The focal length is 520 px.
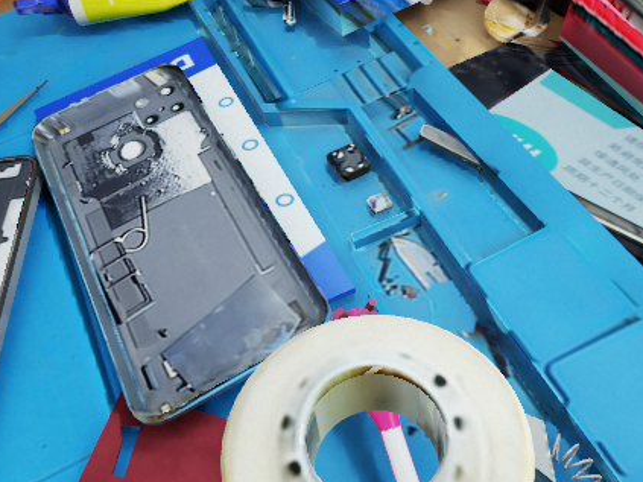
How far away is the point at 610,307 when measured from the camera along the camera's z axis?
6.68 inches

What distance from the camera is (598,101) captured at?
0.226 metres

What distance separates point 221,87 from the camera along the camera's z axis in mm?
266

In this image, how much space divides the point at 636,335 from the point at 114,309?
0.616 feet

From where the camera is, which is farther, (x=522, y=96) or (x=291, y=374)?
(x=522, y=96)

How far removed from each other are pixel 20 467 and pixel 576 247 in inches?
8.39

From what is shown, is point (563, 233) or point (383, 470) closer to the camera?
point (383, 470)

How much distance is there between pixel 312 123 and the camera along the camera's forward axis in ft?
0.817

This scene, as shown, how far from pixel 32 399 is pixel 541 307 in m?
0.189

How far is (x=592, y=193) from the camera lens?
7.83 inches

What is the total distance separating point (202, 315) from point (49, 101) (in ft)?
0.545

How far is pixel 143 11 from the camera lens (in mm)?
303

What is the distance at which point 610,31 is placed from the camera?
0.224 metres

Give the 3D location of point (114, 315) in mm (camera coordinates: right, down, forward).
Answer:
(-78, 30, 202)

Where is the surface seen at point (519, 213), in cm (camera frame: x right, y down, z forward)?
(7.9, -1.0, 20.4)

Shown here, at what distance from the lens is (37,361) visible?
0.205 m

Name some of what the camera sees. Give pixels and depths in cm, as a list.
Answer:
- white tape roll (274, 424): 8.9 cm
